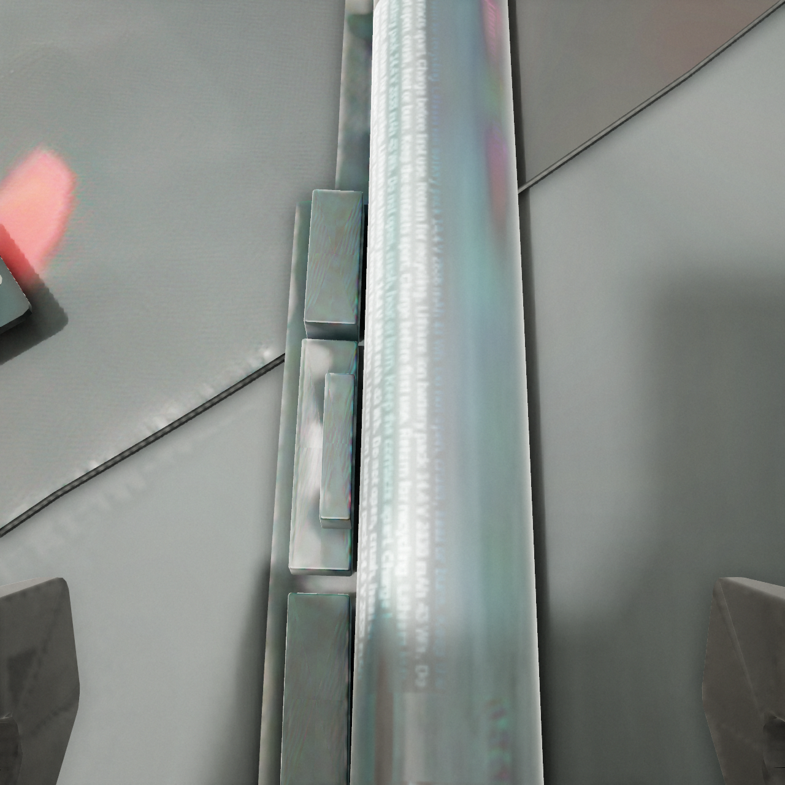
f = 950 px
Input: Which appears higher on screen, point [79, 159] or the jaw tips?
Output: In the image, point [79, 159] appears higher than the jaw tips.
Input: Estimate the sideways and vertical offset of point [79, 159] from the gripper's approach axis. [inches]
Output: To center point [79, 159] on the tool axis, the gripper moves 2.2 inches to the left and 1.6 inches up.
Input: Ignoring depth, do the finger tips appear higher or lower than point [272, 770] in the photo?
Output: In the photo, the finger tips appear higher than point [272, 770].
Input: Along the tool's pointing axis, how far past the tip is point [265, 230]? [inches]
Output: About 3.3 inches.
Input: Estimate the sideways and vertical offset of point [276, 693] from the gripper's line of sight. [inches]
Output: Jog 0.6 inches to the left and 1.1 inches down.
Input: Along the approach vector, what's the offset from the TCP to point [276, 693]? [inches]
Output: It's 1.2 inches.
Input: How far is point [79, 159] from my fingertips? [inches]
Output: Around 4.6 inches, I'd say.
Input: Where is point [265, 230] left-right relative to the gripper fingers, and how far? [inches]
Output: Estimate: 0.9 inches to the left.
